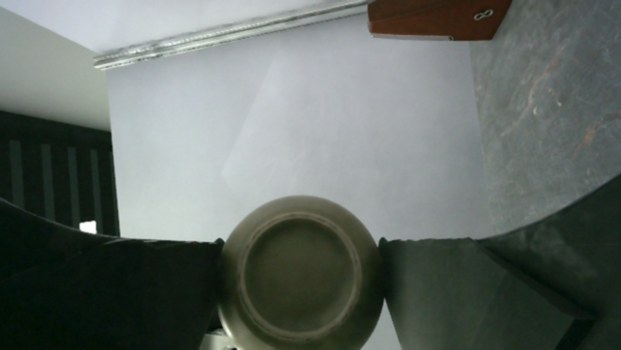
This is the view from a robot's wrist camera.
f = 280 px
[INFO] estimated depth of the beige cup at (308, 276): 0.093 m.
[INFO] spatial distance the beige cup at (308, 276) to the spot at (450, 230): 0.643 m.
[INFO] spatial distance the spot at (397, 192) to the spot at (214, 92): 0.532 m.
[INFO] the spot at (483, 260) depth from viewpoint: 0.049 m.
